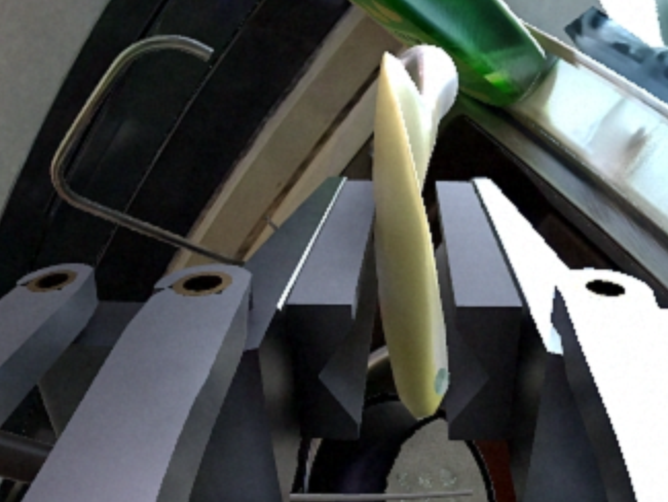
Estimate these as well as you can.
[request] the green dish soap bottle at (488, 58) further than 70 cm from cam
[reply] No.
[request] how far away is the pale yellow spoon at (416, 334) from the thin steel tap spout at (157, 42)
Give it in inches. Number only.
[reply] 12.7
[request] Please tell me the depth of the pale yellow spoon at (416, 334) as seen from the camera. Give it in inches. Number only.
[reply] 3.0
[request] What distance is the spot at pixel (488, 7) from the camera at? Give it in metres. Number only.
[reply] 0.353
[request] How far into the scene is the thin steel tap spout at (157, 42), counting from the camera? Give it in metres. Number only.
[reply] 0.334
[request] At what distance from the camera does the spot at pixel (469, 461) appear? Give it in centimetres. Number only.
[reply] 56.1
